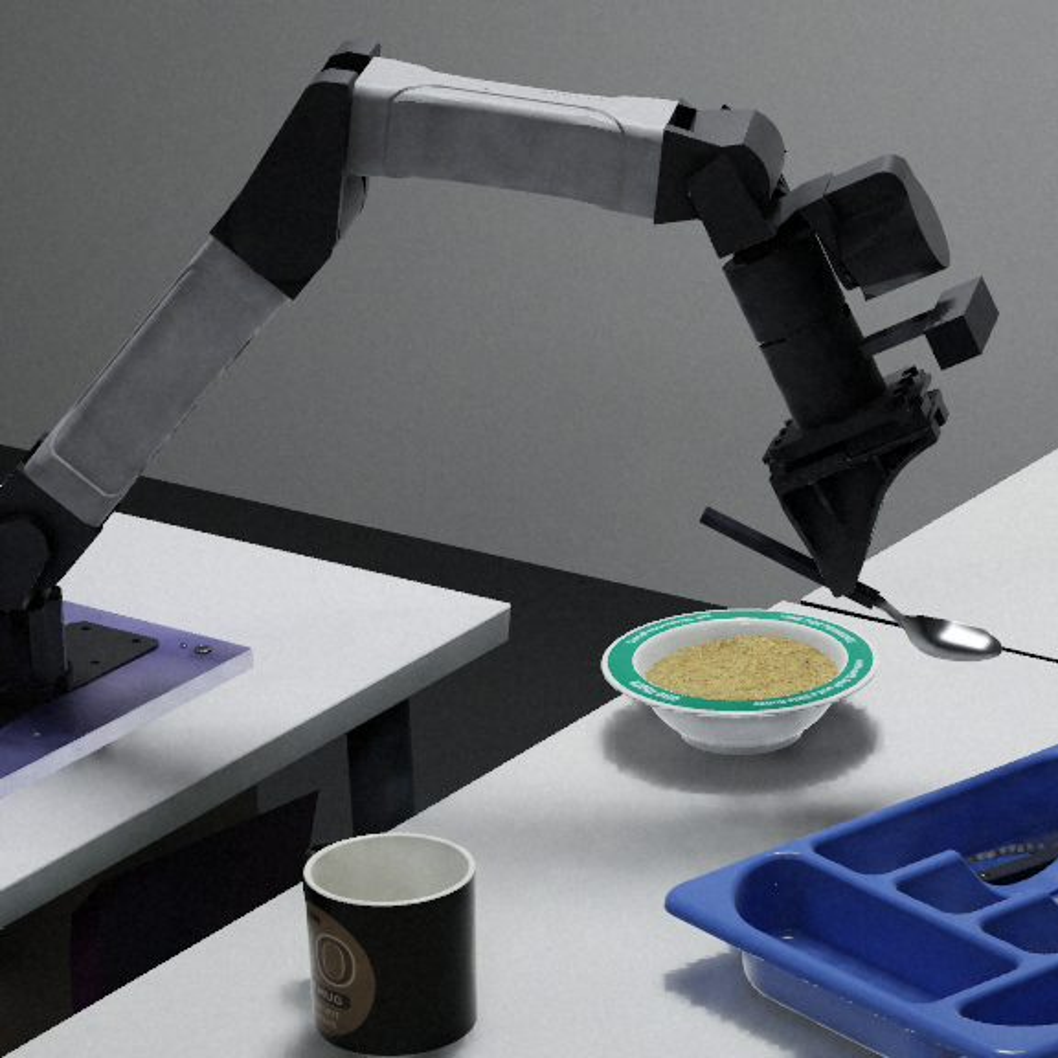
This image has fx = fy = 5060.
What depth would a depth sensor at the camera report for the green-rimmed bowl? Round it. Reply in plain English. It's 3.0 m away.
how wide is the green-rimmed bowl, more than 0.1 m? yes
